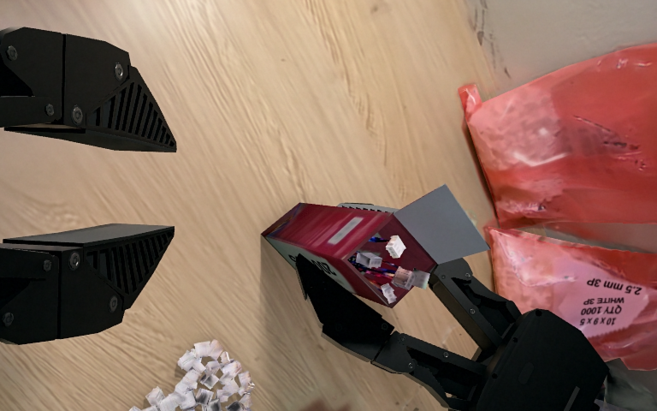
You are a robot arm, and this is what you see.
Which way, and how far, should the hand shift sideways to be centered on the point at (321, 238)? Spell it out.
Answer: Right by seven centimetres.
Does the end effector need a leftward or rightward shift to align with the point at (405, 264)?
Answer: Right.
Alignment to the wire connector @ (395, 247), two components please: lateral and vertical. Spell it out.
Answer: Right by eleven centimetres; down by three centimetres.
The point at (593, 118): nearer than 62 centimetres to the end effector's fingertips? (Y/N)
Answer: Y.
What up/down adjustment of the end effector, in its own frame, centers it on the point at (405, 264)? Spell it out.
Answer: Down by five centimetres.
